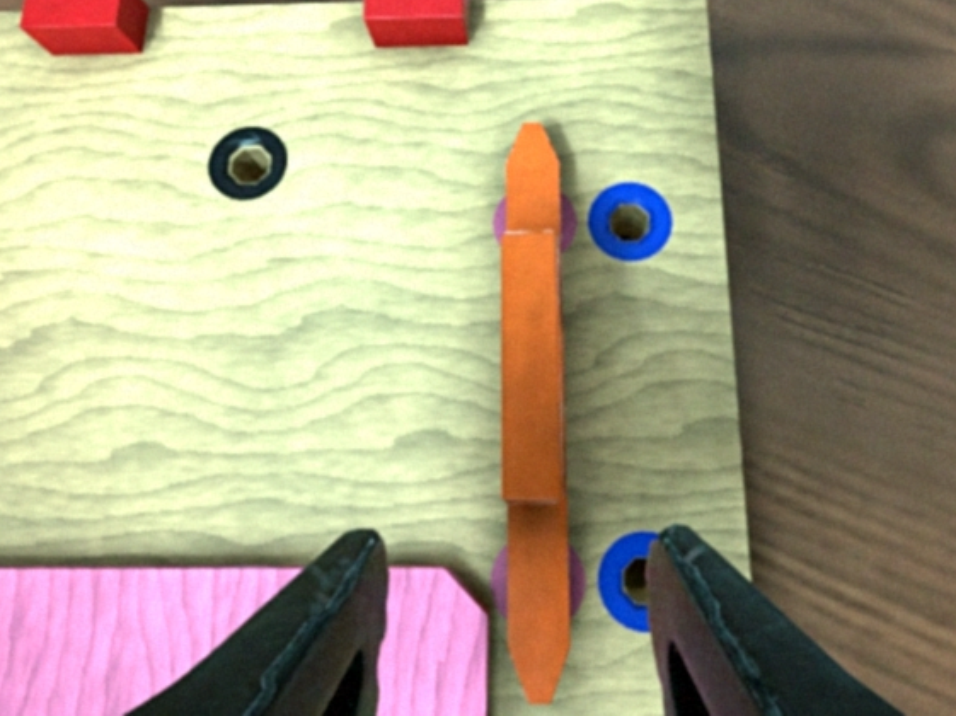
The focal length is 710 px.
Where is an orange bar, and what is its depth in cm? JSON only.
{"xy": [544, 595], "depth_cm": 13.7}
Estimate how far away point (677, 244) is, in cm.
16.6
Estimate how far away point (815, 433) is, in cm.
23.3
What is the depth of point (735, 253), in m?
0.25
